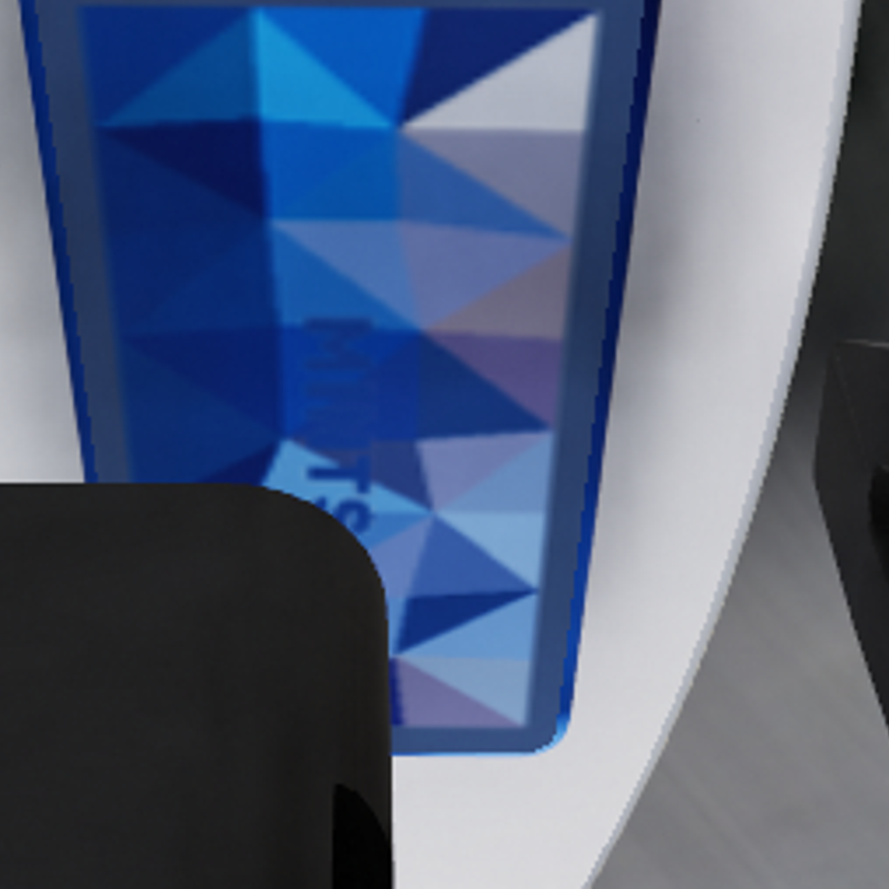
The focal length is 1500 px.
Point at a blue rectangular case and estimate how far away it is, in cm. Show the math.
Pixel: (348, 215)
Edges: (56, 296), (622, 310)
Size in pixels = √((622 − 56)² + (310 − 296)²) = 566 px
Physical size ≈ 4.7 cm
Depth = focal length × physical size / size in pixels = 1500 × 4.7 / 566 = 12.5 cm
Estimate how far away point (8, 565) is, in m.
0.05
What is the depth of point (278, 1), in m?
0.11
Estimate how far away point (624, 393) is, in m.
0.16
